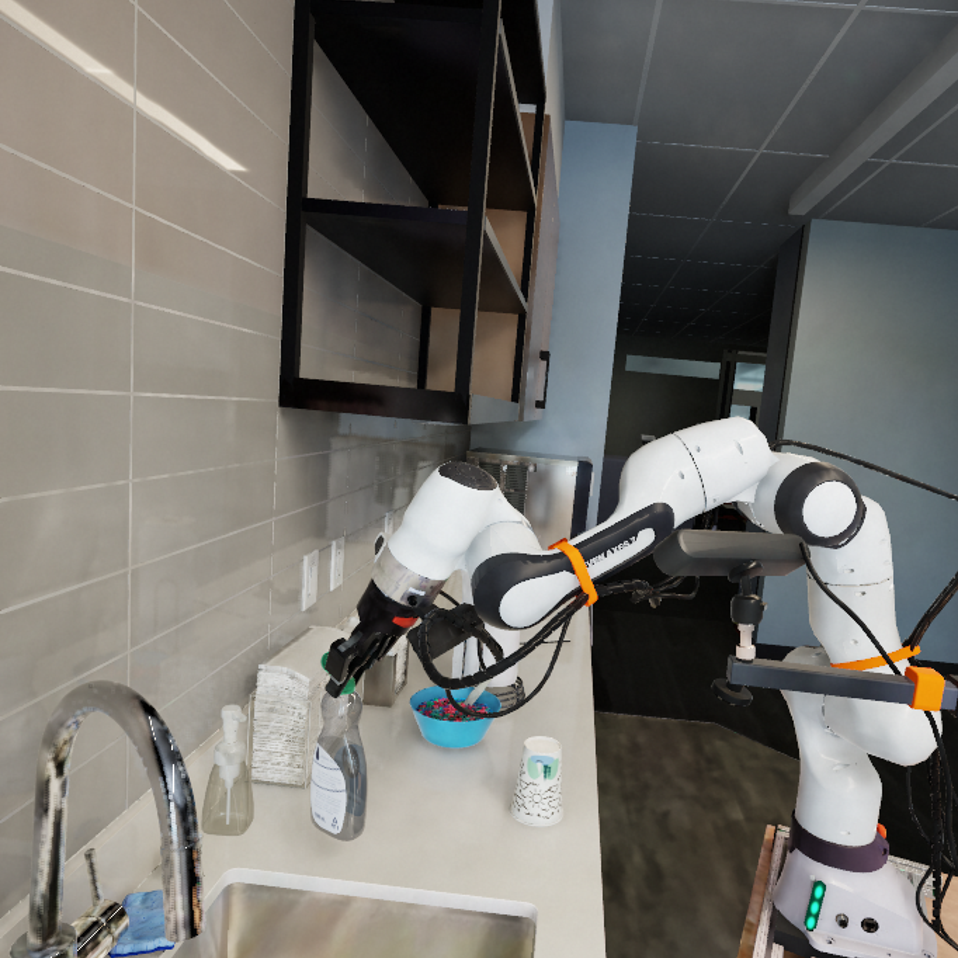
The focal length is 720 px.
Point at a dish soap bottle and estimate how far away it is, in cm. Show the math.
Pixel: (340, 722)
Edges: (339, 696), (339, 839)
Size in pixels = 839 - 696 = 143 px
True size ~ 19.6 cm
Depth = focal length * true size / size in pixels = 720 * 19.6 / 143 = 98.7 cm
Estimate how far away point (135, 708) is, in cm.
56.1
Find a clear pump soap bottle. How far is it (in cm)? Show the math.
Pixel: (221, 818)
Edges: (227, 765), (227, 835)
Size in pixels = 835 - 765 = 70 px
True size ~ 10.1 cm
Depth = focal length * true size / size in pixels = 720 * 10.1 / 70 = 103.9 cm
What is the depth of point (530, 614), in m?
0.815
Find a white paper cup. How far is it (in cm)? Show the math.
Pixel: (541, 783)
Edges: (536, 736), (536, 827)
Size in pixels = 827 - 736 = 91 px
True size ~ 13.6 cm
Depth = focal length * true size / size in pixels = 720 * 13.6 / 91 = 107.6 cm
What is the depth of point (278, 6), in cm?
107.5
